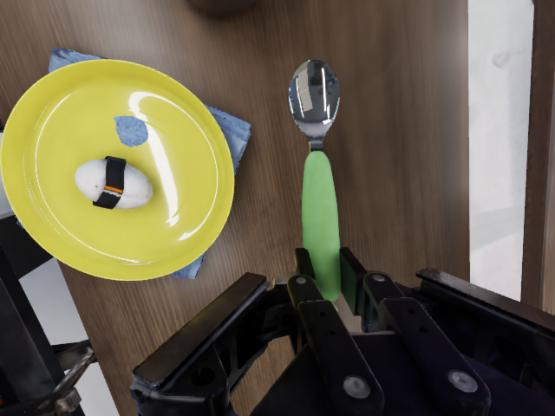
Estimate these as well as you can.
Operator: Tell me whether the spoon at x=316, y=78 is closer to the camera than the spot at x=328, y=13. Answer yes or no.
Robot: yes
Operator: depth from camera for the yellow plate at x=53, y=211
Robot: about 0.254 metres
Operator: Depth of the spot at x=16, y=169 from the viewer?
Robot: about 0.235 metres
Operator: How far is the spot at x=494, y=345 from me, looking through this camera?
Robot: about 0.101 metres
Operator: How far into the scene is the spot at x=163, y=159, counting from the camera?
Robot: about 0.252 metres
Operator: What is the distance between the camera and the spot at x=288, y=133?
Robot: about 0.287 metres
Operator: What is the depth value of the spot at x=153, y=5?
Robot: about 0.249 metres
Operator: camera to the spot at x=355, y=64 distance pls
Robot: about 0.278 metres
